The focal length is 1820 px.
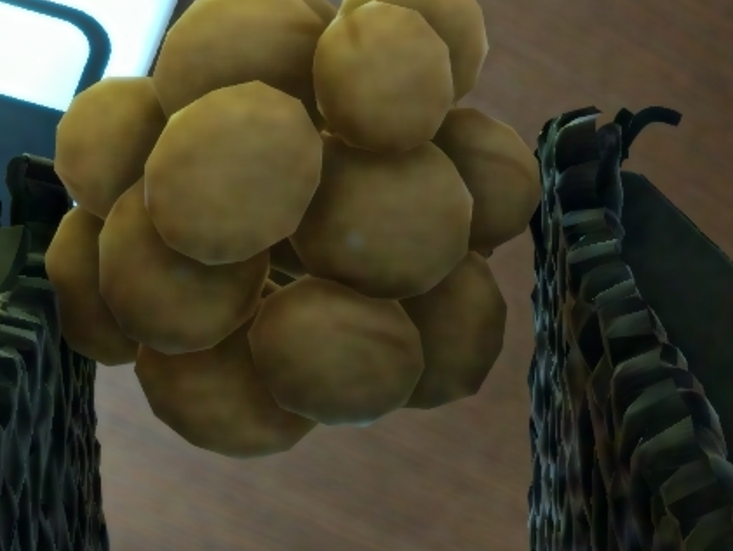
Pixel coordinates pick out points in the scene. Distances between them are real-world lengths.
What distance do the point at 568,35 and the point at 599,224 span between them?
0.16 m

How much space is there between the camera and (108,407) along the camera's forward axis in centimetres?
27.3

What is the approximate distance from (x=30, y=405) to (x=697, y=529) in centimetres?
2.5

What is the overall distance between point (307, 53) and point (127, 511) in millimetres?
227

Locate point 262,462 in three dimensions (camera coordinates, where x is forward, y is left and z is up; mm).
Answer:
(282, 16, -29)

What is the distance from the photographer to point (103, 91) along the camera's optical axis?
0.07 m

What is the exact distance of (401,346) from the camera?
70 mm

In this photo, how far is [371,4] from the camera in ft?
0.23

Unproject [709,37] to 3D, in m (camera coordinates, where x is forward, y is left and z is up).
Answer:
(0.229, -0.043, 0.030)

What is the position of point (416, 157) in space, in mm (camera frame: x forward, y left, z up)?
(70, -2, 4)

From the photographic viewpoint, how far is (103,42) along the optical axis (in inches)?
7.89

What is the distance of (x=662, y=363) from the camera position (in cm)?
6.3

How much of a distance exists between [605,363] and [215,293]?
1.5cm

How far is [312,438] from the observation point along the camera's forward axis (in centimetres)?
27.9

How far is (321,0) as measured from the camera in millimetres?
78

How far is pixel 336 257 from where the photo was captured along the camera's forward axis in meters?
0.07
